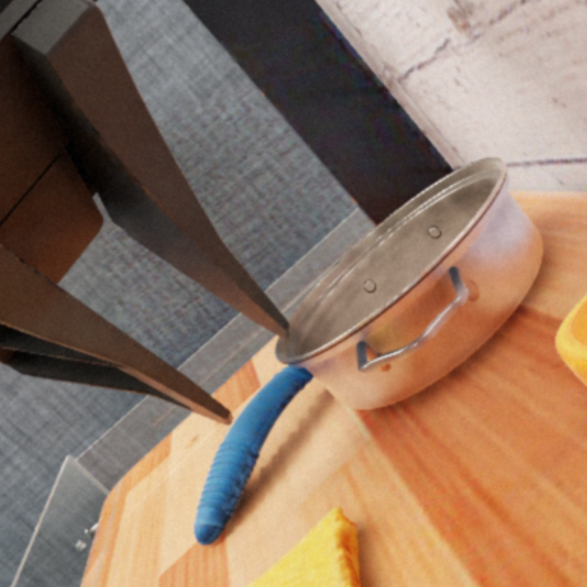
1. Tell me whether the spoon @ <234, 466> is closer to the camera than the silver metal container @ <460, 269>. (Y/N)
N
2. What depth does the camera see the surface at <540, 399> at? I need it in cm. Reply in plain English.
Its depth is about 19.0 cm.
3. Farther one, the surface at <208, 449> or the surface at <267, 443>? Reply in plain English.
The surface at <208, 449> is the more distant one.
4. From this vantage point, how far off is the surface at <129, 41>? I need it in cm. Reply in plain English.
Roughly 45.9 cm from the viewpoint.
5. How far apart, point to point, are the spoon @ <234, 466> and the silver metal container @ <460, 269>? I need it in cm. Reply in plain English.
Around 10.6 cm, point to point.
